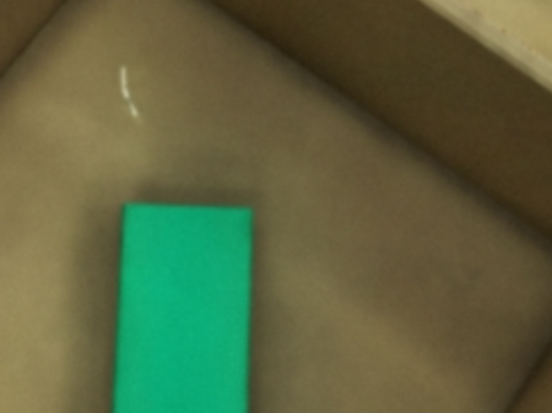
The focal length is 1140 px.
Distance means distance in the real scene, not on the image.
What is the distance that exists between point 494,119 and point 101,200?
0.091 m

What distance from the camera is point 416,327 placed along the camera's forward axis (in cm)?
26.2

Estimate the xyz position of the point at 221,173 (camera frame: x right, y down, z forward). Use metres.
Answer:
(-0.013, -0.008, 0.265)

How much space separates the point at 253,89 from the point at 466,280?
0.068 metres

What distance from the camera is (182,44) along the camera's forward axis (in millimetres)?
272

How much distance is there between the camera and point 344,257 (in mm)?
264

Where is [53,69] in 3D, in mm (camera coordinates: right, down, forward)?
(-53, -33, 268)

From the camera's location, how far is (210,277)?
0.245 metres

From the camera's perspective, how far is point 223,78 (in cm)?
27.1

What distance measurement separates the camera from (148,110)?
0.267 metres

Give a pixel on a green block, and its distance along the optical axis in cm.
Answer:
[169, 273], 24.4 cm

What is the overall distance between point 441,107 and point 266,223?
50 mm

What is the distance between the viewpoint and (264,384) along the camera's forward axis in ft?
0.841

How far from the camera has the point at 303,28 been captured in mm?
253
